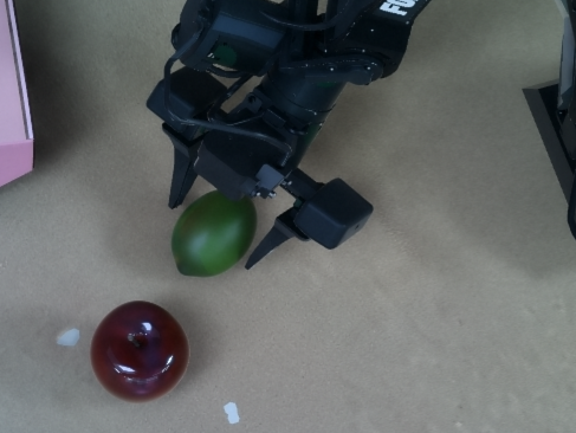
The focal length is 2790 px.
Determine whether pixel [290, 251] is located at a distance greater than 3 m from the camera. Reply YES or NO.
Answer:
NO
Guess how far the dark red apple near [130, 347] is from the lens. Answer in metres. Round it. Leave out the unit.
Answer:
2.1
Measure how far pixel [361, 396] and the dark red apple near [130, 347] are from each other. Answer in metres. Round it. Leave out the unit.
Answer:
0.2
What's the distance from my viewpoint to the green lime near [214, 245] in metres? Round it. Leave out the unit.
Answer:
2.1
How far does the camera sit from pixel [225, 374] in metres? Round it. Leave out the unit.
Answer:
2.2
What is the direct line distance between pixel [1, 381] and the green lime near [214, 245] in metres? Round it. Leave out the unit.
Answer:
0.2
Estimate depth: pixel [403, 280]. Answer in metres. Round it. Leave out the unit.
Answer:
2.2
